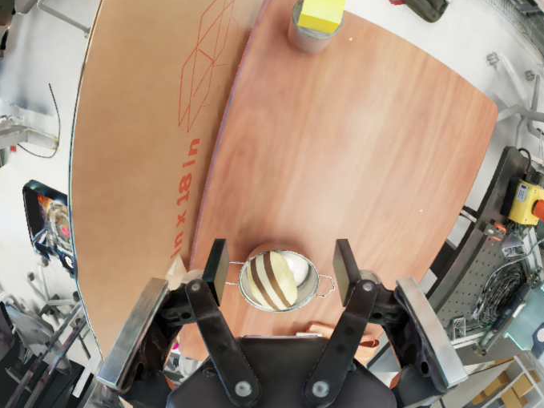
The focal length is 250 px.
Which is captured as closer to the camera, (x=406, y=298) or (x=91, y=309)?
(x=406, y=298)

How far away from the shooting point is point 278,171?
27.7 centimetres

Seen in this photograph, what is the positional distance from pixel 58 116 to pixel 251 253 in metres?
1.334

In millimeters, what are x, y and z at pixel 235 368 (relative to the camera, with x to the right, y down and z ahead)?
(-13, 57, 74)

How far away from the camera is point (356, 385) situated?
7.0cm

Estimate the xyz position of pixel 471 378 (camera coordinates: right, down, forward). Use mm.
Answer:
(793, 708, 607)

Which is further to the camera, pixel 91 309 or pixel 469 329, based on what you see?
pixel 469 329

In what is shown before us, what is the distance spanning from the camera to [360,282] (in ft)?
0.370

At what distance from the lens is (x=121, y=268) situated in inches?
7.64

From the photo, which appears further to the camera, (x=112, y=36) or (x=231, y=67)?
(x=231, y=67)

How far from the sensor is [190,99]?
217mm

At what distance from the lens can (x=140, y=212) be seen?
20.4 cm

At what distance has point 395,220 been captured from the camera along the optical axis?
0.978 ft

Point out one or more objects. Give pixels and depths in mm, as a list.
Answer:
- yellow striped toy (278, 280): 243 mm
- yellow cube (324, 9): 138 mm
- yellow stop box (530, 199): 271 mm

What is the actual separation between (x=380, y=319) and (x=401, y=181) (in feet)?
0.711

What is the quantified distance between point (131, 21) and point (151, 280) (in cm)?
14.7

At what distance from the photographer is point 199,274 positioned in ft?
0.421

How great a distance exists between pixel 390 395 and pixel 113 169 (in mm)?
198
